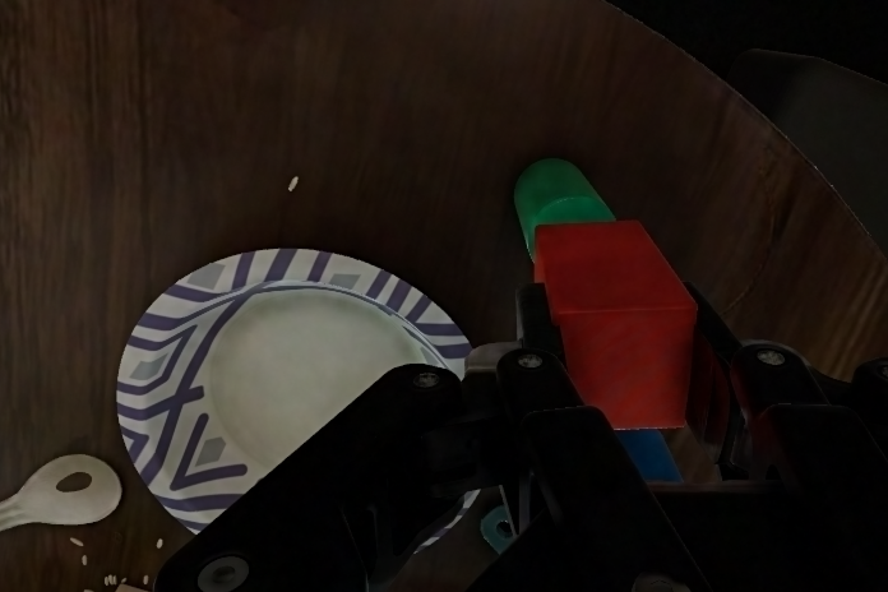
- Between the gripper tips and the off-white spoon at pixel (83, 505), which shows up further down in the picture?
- the off-white spoon at pixel (83, 505)
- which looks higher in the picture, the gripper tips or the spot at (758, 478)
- the gripper tips
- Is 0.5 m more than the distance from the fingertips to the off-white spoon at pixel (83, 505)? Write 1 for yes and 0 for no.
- 1
